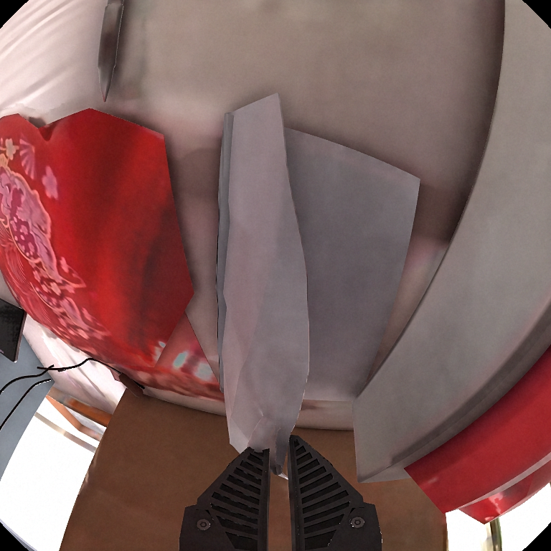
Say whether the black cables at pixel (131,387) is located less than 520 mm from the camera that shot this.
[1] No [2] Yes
2
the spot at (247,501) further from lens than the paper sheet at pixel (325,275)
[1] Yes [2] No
2
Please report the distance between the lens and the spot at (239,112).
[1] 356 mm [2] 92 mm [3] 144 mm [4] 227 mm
2
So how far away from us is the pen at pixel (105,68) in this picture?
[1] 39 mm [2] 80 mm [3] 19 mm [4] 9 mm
2
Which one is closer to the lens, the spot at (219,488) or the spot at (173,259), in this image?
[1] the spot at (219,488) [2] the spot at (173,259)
1
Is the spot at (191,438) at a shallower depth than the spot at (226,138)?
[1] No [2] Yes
1
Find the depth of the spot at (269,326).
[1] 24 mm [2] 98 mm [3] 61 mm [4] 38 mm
2
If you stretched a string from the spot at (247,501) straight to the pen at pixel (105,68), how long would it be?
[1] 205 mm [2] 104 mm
1
